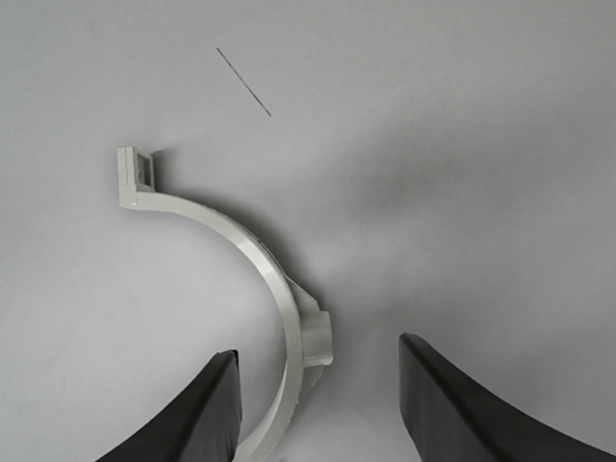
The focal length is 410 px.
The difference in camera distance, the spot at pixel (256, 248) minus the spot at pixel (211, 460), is 5 cm.
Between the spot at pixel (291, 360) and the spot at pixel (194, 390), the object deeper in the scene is the spot at pixel (291, 360).
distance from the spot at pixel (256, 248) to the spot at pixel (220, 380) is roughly 5 cm
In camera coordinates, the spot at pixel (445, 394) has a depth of 9 cm.
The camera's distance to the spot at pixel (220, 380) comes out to 10 cm.
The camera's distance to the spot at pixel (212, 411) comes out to 9 cm.
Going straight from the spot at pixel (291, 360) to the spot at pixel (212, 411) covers 5 cm.
